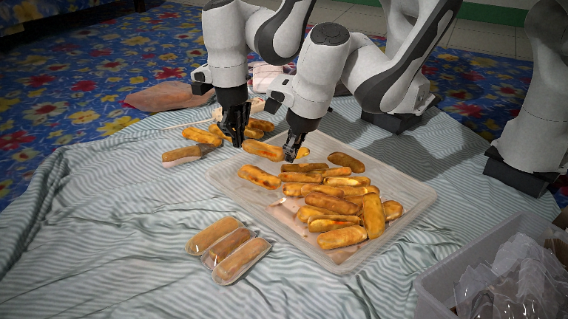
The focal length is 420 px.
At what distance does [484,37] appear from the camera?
2117 mm

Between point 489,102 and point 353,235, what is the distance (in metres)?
0.930

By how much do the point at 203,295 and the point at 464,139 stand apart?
0.909 meters

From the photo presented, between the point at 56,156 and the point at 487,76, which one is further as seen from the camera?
the point at 487,76

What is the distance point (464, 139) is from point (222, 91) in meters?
0.775

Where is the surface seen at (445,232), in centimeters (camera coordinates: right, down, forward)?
(35.9, 16.3, 93.5)

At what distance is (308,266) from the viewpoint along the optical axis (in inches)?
32.84

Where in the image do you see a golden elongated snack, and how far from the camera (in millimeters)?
(265, 153), 1005 millimeters

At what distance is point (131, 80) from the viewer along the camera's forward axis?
5.133 feet

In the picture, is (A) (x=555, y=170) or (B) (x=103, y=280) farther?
(A) (x=555, y=170)

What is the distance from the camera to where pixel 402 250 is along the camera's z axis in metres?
0.888

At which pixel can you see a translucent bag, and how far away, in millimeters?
(529, 272), 731 millimeters

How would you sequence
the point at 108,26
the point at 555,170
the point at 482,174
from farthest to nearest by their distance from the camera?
the point at 108,26
the point at 482,174
the point at 555,170

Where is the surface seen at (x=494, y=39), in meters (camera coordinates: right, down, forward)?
(1.047, -0.598, 2.094)

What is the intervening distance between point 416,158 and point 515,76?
839 millimetres

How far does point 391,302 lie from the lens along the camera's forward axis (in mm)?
783

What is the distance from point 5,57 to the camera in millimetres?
1714

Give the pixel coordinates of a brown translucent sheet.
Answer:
[171,91]

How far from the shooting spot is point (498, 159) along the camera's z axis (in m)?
1.090

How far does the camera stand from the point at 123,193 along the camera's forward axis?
1.016m
